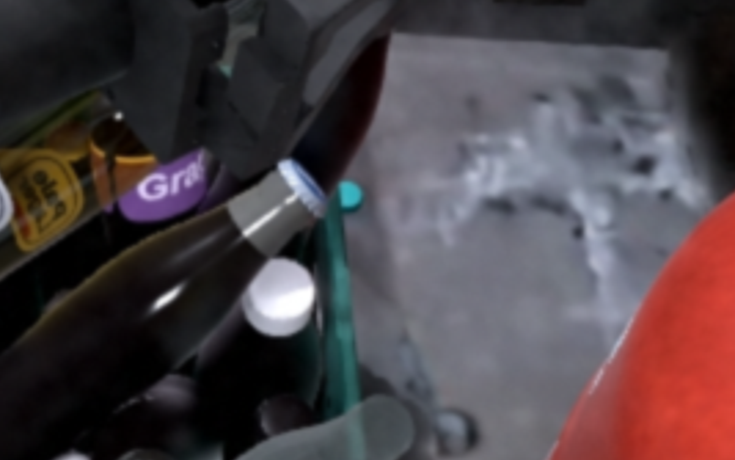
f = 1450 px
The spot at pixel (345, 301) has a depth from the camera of 66.6 cm.
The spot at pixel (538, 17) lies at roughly 108.3 cm from the camera.
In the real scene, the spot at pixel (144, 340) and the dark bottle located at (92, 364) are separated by 2.5 cm, point to point.
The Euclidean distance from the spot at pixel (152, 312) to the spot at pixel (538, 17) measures 55.5 cm.
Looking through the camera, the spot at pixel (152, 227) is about 70.4 cm away.
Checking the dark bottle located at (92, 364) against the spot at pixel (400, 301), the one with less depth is the dark bottle located at (92, 364).
